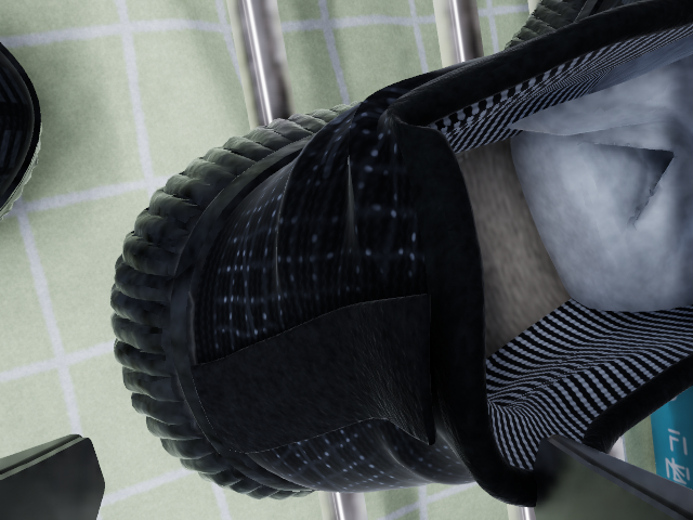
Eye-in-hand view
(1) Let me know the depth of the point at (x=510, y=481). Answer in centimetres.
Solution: About 10.2 cm from the camera.
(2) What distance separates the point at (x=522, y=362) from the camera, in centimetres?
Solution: The point at (x=522, y=362) sits about 17.8 cm away.
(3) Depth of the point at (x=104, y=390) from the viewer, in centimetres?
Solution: 23.9 cm, roughly.
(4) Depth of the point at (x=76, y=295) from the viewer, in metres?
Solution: About 0.233 m from the camera.
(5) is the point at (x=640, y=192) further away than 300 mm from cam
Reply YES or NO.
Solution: NO
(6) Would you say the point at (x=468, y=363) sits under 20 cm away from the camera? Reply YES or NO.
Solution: YES
